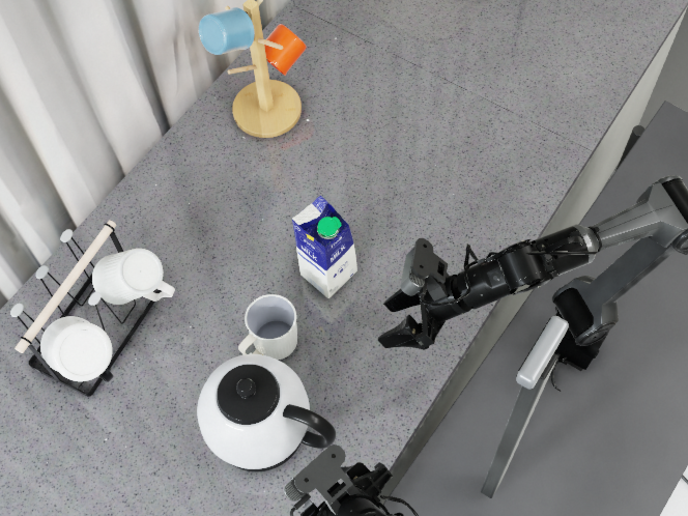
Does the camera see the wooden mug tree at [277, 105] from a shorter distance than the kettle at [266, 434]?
No.
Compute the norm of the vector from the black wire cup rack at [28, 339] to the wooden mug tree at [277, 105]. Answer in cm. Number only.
67
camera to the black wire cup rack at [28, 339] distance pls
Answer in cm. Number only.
141
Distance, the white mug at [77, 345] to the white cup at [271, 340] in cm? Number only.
30
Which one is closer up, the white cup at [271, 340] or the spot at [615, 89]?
white cup at [271, 340]
